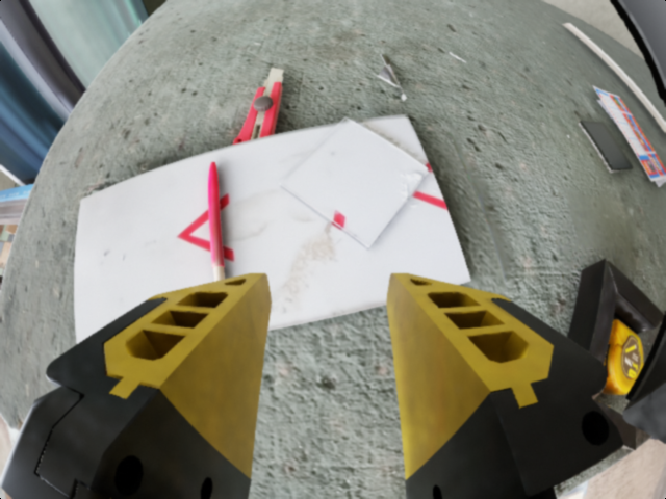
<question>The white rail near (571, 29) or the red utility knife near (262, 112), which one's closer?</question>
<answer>The red utility knife</answer>
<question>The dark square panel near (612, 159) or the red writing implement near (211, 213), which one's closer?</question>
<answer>The red writing implement</answer>
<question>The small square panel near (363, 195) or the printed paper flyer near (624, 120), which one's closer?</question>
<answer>The small square panel</answer>
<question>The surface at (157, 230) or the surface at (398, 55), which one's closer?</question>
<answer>The surface at (157, 230)</answer>
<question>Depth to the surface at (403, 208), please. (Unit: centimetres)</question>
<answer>Approx. 22.6 cm</answer>
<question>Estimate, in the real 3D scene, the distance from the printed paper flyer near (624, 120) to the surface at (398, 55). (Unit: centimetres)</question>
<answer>Approx. 47.7 cm</answer>
